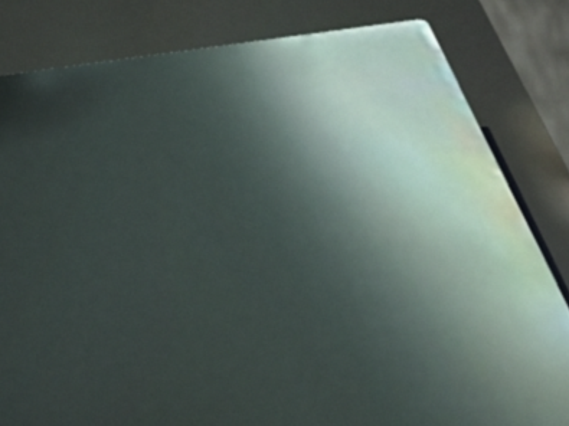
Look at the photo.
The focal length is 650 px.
### Say the depth of the spot at <131, 402>. Measure in cm. Answer in JSON.
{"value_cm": 23.0}

### depth from camera for the spot at <98, 340>
Measure in cm. Answer in JSON.
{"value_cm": 24.4}

### What's the range from the camera to the spot at <527, 272> (cm)? Answer in JSON.
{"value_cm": 25.2}

### Is the spot at <68, 32> in excess of 40 centimetres from the lens? Answer in JSON.
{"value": true}

### Find the distance between the spot at <345, 228> and the camera. Measure in cm. Answer in JSON.
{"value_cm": 26.8}

### i need the depth for the spot at <519, 71>
Measure in cm. Answer in JSON.
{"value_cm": 179.2}

